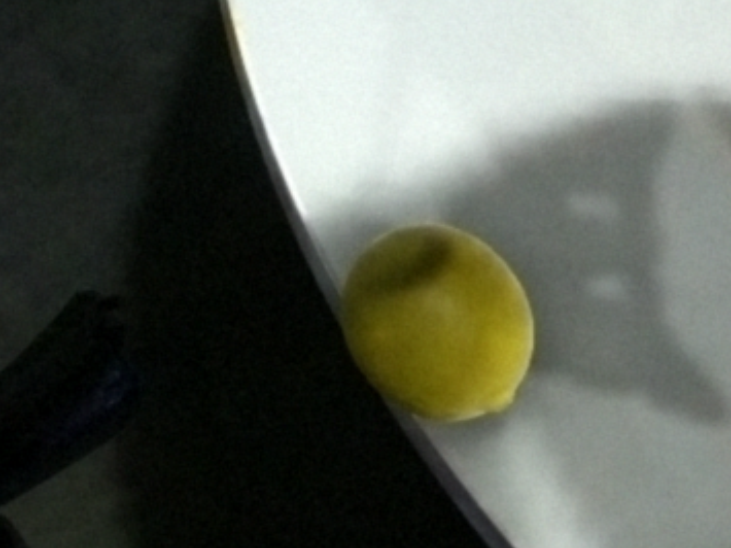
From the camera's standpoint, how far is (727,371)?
1.066 meters

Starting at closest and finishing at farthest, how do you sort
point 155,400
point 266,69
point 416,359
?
point 416,359 < point 266,69 < point 155,400

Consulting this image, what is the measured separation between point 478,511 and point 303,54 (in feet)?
0.570

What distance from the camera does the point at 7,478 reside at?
1.090 metres

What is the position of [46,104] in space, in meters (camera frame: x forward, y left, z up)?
(2.010, 0.185, 0.099)

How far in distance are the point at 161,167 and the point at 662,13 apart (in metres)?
0.879

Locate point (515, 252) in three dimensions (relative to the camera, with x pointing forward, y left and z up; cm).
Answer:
(108.6, -4.7, 0.7)

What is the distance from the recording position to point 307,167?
3.607 ft

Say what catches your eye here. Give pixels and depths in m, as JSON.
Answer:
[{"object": "lemon", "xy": [425, 338], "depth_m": 1.012}]

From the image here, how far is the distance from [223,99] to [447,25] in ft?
2.932

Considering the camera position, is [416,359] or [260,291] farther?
[260,291]

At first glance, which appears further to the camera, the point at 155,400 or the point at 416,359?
the point at 155,400

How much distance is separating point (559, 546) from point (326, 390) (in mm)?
889

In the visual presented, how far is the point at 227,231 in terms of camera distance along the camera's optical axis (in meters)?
1.969

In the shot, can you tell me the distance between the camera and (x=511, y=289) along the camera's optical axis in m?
1.025

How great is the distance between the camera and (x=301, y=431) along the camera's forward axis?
1901 millimetres

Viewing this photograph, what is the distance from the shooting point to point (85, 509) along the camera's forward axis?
1867mm

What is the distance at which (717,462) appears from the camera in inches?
41.28
